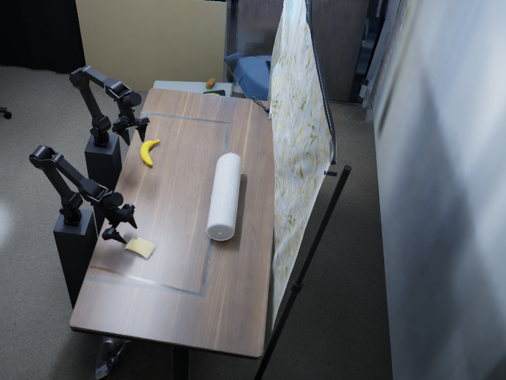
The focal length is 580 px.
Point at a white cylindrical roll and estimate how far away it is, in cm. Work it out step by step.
Location: (229, 164)
Edges: (211, 194), (238, 199)
Apparent size = √((238 - 211)² + (199 - 194)²) = 27 px
Actual size ≈ 12.0 cm
Depth = focal length × actual size / apparent size = 580 × 12.0 / 27 = 257.8 cm
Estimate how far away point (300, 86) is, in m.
2.146
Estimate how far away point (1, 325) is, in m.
3.178
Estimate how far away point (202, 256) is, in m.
2.431
